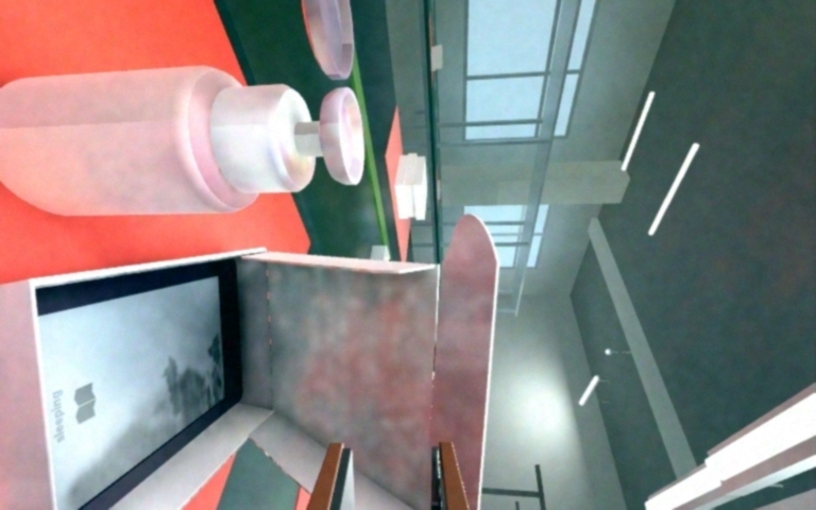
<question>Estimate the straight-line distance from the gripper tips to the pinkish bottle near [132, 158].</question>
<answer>145 mm</answer>
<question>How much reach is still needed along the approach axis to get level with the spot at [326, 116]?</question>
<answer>44 mm</answer>
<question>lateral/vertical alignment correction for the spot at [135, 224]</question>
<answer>151 mm left and 63 mm up</answer>
